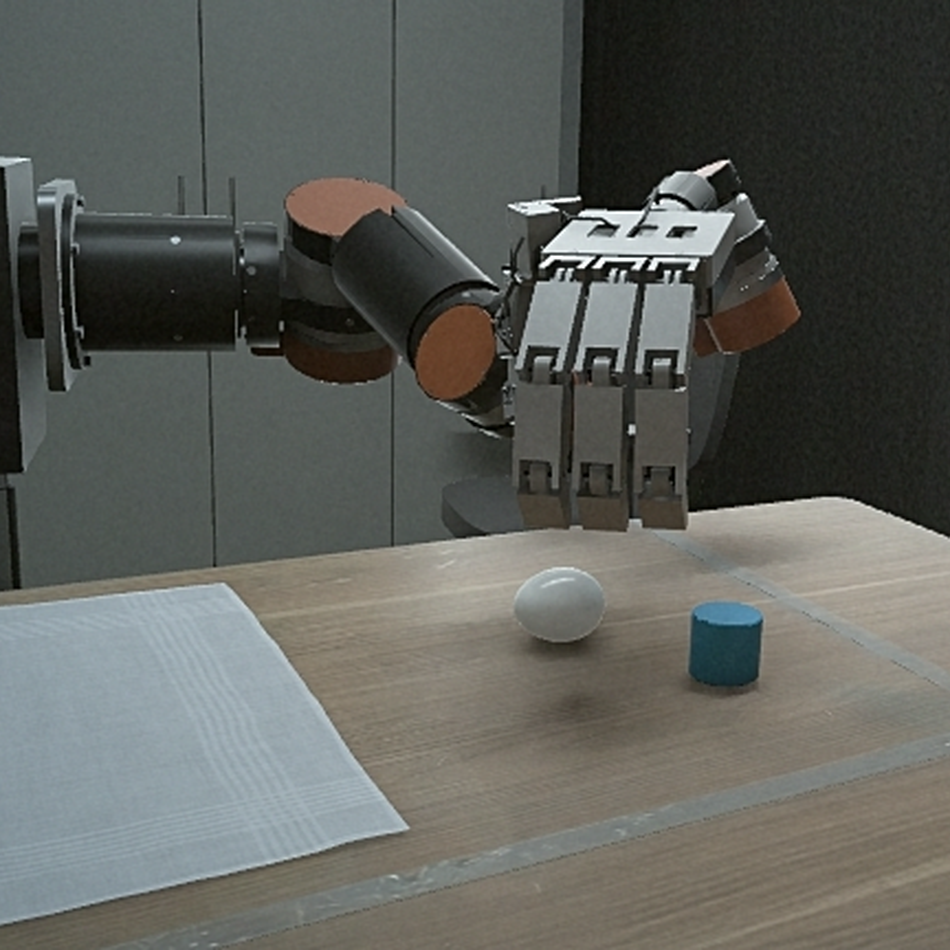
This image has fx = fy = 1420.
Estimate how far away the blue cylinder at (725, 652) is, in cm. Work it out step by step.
Actual span ≈ 5.2 cm
Endpoints: (725, 602), (725, 685)
Span in the image = 685 - 602 = 83 px
Depth = focal length × actual span / span in the image = 1420 × 5.2 / 83 = 89.0 cm
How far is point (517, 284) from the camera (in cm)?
88.9
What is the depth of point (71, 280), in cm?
129.5
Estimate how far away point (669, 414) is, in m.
0.757
